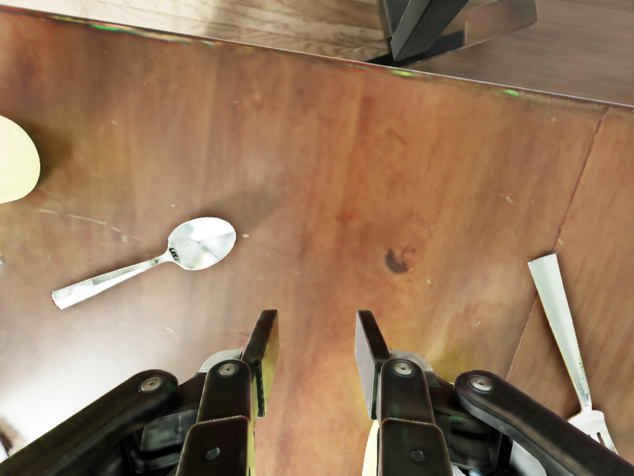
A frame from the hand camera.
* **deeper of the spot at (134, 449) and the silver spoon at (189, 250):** the silver spoon at (189, 250)
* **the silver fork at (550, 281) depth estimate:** 0.197 m
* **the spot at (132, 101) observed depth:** 0.194 m
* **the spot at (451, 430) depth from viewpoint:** 0.075 m
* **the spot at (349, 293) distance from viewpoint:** 0.213 m
